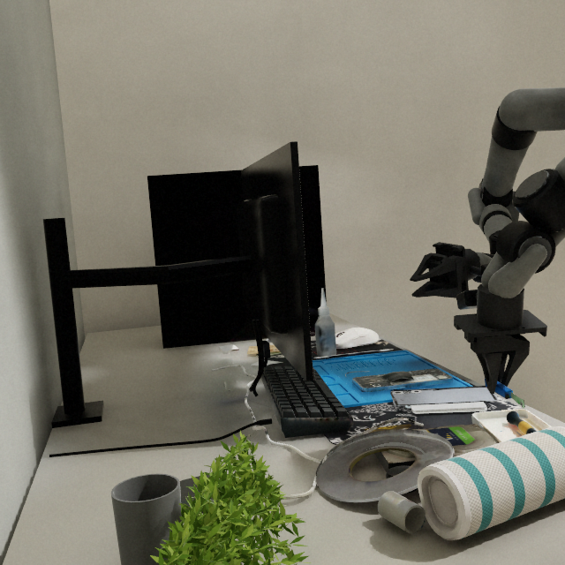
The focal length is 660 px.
Prompt: From the camera's point of view, which is nearer: the striped cylindrical speaker near (531, 485) or the green plant near (245, 487)? Reply in plain English.
Response: Closer: the green plant

Prompt: Could you tell me how far apart the green plant near (245, 487) and the short grey tube near (397, 505) really are? Reply in plain English.
Response: Just about 0.18 m.

Prompt: Please tell me the depth of the disassembled phone near (360, 383) as seen from the camera. Reply in plain English.
Response: Somewhere near 1.15 m.

Prompt: how far away is point (0, 436) from the camera in this shot
Reply in plain English.
Response: Depth: 0.72 m.

Prompt: How much farther from the camera is the black keyboard near (323, 411) than the short grey tube near (397, 505)? Reply in plain English.
Response: by 0.29 m

Prompt: Point (305, 192) is how far from the camera? Reply in plain English.
Response: 1.64 m from the camera.

